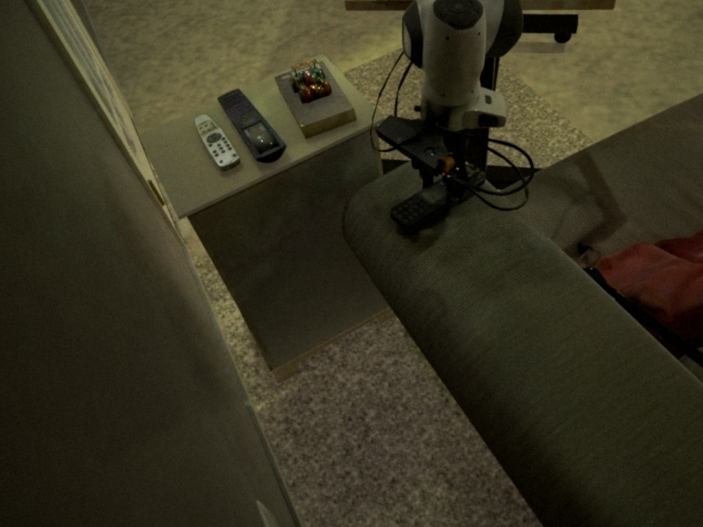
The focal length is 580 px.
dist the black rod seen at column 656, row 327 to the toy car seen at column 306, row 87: 74.5cm
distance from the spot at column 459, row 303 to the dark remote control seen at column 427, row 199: 21.3cm
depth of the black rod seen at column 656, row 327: 97.9cm
